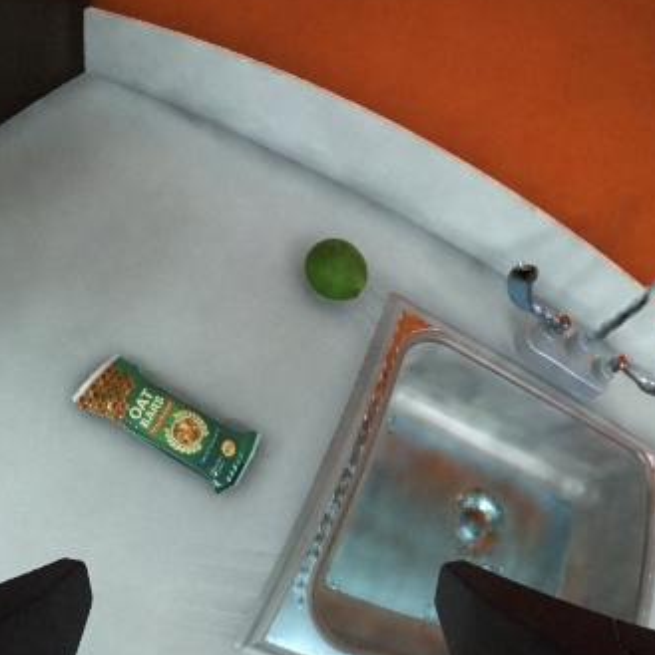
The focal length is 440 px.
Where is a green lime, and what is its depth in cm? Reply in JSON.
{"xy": [343, 275], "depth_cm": 38.5}
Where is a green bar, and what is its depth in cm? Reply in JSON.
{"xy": [174, 419], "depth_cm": 30.6}
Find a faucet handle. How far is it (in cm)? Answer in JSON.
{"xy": [562, 323], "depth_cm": 39.8}
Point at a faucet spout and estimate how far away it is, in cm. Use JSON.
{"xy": [654, 289], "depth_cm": 32.1}
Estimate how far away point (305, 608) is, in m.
0.265
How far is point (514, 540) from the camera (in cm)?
43.1
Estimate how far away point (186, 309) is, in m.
0.387
